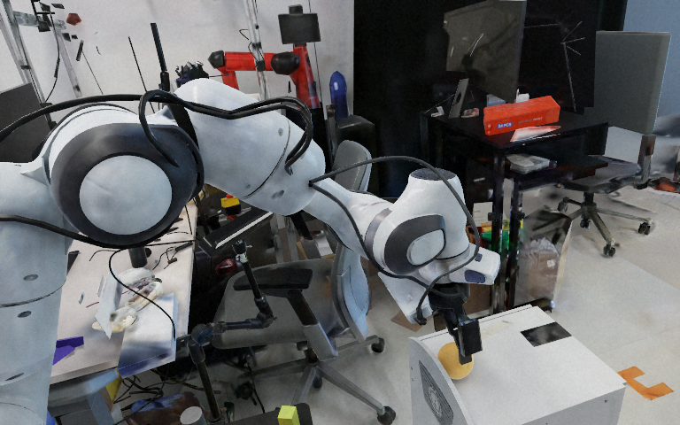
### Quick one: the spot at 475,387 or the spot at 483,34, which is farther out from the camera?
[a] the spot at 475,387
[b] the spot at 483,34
b

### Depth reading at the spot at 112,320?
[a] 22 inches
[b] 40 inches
b

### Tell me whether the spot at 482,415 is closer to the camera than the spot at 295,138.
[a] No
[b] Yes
a

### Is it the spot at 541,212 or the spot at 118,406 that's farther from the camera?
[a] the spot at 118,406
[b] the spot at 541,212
b

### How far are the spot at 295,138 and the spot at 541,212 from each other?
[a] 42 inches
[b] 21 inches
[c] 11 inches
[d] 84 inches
d

